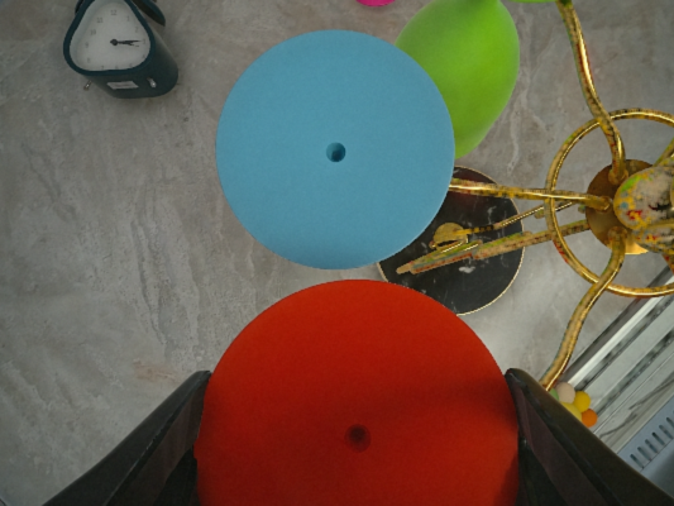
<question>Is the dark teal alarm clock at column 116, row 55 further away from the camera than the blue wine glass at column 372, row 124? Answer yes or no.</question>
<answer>Yes.</answer>
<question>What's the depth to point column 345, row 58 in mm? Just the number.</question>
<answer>128</answer>
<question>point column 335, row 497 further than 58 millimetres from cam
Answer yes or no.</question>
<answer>Yes.</answer>
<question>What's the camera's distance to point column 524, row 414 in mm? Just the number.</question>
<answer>88</answer>
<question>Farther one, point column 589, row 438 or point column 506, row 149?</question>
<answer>point column 506, row 149</answer>
